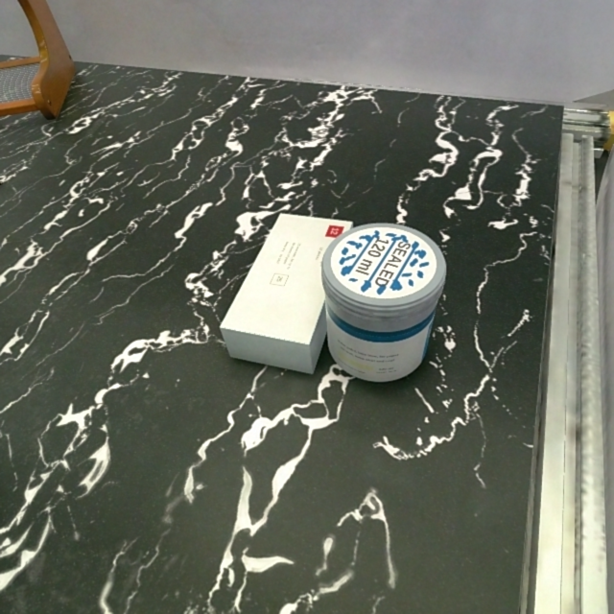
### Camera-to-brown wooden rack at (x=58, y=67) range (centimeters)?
Approximately 58.1 cm.

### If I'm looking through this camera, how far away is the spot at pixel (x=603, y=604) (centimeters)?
Approximately 18.7 cm.

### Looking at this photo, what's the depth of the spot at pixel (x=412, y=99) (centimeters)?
Approximately 50.4 cm.

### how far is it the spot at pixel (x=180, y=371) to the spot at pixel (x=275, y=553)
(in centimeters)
Approximately 12.3 cm.

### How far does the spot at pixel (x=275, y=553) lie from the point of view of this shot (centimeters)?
Approximately 20.1 cm.

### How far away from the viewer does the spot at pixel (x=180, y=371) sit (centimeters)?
Approximately 27.3 cm.

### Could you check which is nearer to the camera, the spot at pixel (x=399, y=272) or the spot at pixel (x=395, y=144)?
The spot at pixel (x=399, y=272).

